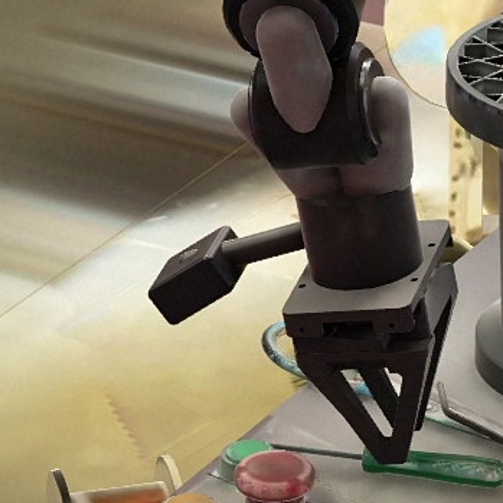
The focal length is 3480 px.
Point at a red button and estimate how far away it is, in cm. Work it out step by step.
Position in the image: (281, 472)
Edges: (235, 478), (315, 478)
Size in pixels = 315 − 235 = 80 px
True size ≈ 4.0 cm
Depth = focal length × true size ÷ size in pixels = 3480 × 4.0 ÷ 80 = 174.0 cm
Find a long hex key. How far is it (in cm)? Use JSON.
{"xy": [474, 427], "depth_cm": 179.9}
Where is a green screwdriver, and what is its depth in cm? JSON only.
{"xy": [447, 464], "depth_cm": 175.5}
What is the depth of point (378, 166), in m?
1.659
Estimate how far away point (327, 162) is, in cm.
163.7
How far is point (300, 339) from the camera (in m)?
1.698
